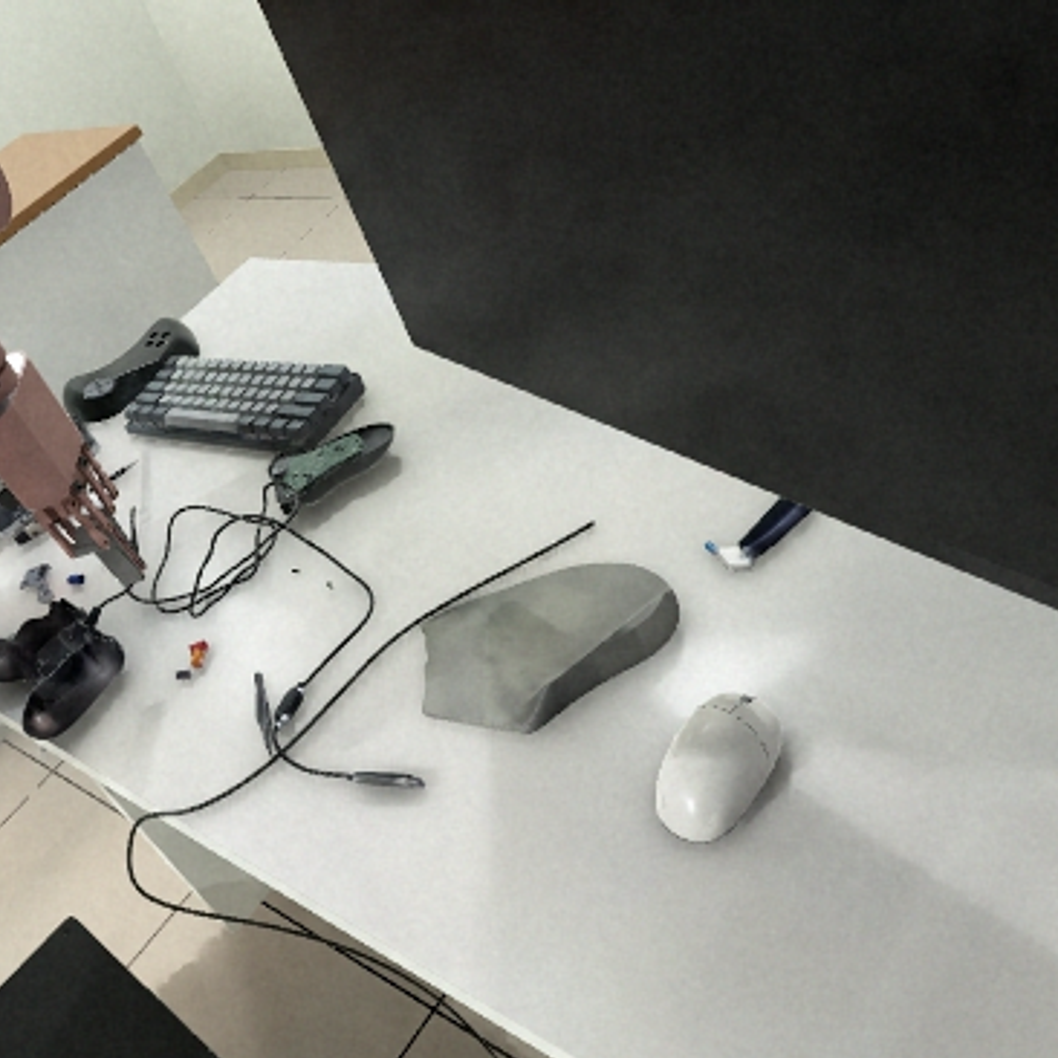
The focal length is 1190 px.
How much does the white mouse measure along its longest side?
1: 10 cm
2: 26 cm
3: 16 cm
1
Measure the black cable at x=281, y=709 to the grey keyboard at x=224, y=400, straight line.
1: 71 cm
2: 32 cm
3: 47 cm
3
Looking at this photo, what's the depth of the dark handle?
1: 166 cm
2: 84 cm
2
